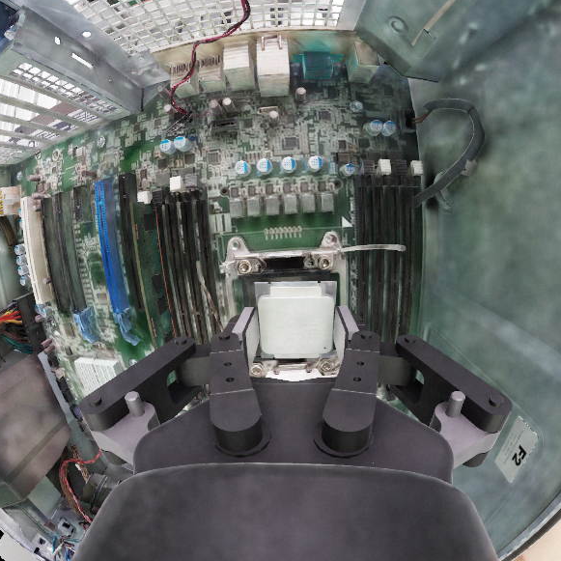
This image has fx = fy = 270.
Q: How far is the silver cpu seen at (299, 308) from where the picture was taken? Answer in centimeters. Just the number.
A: 14.8
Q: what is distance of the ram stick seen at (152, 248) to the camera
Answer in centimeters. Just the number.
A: 14.6
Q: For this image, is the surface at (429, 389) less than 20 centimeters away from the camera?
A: yes
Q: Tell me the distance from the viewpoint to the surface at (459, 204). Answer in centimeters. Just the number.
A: 12.0
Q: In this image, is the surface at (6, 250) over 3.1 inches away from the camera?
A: yes
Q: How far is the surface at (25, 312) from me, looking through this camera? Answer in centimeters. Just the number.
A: 16.1
